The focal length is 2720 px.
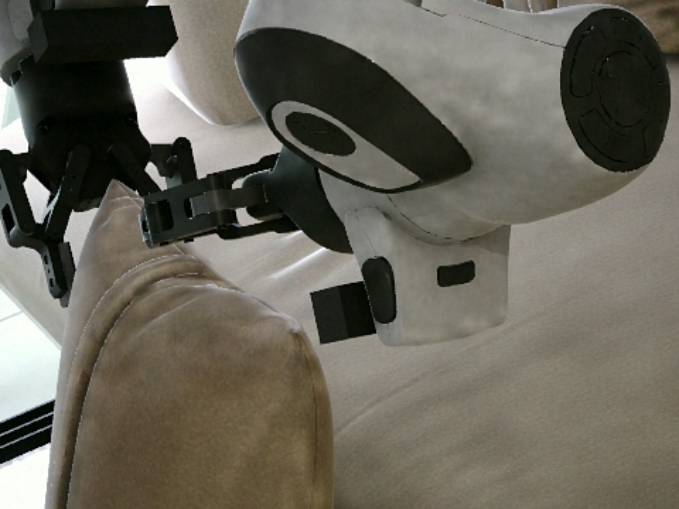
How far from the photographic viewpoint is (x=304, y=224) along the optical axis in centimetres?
129.5

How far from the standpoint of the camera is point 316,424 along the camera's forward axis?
1548 millimetres

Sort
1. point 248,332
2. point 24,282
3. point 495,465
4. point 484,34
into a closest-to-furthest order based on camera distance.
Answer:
point 484,34, point 248,332, point 495,465, point 24,282

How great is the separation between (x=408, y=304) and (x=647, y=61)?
0.566 feet

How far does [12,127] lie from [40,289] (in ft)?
0.90

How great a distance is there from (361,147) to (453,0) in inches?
2.86

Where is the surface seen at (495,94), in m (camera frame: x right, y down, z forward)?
(0.064, -0.066, 1.121)

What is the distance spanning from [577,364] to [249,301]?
12.03 inches

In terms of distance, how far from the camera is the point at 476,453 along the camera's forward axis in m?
1.73

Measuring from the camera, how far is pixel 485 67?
111.9 cm

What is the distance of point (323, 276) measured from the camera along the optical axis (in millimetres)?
2021

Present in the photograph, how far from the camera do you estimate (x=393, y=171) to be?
1152mm

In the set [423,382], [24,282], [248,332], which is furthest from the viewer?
[24,282]

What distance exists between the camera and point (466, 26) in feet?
3.68

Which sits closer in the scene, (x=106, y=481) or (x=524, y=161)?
(x=524, y=161)

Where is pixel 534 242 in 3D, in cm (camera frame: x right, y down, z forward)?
(14.0, -0.9, 196.3)

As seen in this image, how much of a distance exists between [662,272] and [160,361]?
0.45m

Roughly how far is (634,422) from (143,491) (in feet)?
1.08

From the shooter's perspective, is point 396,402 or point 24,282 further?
point 24,282

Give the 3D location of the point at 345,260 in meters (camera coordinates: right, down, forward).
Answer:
(0.005, 0.005, 2.031)

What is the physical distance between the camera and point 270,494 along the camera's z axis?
1.55 meters

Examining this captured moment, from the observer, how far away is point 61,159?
174.8cm
